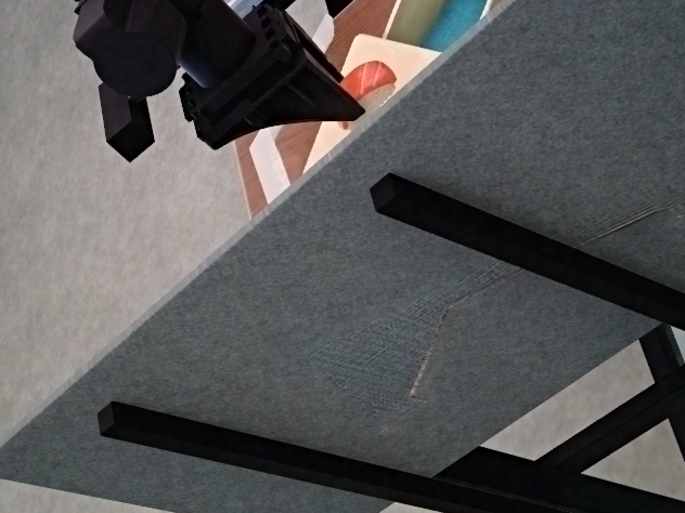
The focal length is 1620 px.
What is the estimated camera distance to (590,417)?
204.0cm

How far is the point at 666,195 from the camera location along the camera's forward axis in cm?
115.4

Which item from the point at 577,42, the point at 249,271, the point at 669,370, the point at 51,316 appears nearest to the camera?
the point at 577,42

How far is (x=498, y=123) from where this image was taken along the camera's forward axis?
1.043 meters

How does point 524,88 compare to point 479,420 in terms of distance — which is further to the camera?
point 479,420

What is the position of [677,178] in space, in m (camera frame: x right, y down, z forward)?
(0.236, -0.055, 1.139)

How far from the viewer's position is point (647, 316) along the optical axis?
1.250 m

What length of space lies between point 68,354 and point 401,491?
5.355 ft

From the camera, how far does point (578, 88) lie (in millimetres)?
1031

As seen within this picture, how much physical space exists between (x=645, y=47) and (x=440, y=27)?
36.5 cm

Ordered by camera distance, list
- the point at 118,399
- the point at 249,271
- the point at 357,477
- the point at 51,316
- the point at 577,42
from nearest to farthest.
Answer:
1. the point at 577,42
2. the point at 249,271
3. the point at 118,399
4. the point at 357,477
5. the point at 51,316

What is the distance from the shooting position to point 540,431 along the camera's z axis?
209.3 centimetres

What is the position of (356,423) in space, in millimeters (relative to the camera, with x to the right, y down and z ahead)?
(11, 137, 1336)

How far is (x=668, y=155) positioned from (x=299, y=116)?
0.924ft

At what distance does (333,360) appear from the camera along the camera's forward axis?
124.5 centimetres

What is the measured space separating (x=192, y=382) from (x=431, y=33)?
365mm

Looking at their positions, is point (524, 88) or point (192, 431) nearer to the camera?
point (524, 88)

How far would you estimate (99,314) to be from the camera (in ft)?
9.548

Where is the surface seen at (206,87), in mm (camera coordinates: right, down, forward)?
(-101, -126, 1200)

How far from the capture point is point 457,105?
1.019 metres

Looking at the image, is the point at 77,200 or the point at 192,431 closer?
the point at 192,431

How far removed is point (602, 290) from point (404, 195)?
221 millimetres

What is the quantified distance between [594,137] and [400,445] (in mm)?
407
